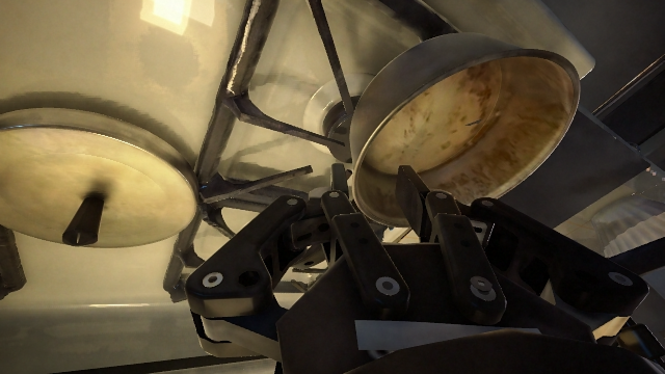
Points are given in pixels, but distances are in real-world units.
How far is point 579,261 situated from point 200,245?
16.54 inches

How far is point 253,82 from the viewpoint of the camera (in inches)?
9.19

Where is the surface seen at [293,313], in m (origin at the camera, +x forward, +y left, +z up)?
(0.075, 0.010, -0.033)

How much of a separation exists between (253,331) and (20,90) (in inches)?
9.40

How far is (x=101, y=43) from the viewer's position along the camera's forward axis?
17.7cm

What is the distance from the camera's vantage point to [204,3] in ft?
0.57

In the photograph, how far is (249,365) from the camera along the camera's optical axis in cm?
41.4

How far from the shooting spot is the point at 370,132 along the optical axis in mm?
179

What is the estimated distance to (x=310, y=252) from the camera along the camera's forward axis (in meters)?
0.27

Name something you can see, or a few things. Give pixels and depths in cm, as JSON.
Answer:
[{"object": "silver pot lid", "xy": [65, 176], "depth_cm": 20.6}, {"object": "burner grate", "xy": [207, 177], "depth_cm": 26.6}]

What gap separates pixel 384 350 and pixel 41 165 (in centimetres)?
25.4

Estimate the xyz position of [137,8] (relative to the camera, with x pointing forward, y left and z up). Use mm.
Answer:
(168, 116, 106)

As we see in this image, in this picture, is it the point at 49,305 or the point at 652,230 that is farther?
the point at 652,230

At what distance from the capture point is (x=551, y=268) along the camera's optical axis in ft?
0.32

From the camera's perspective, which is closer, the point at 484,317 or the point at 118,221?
the point at 484,317

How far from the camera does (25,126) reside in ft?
0.57

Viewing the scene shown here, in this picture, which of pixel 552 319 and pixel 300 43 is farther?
pixel 300 43

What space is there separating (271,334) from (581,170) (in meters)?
0.50
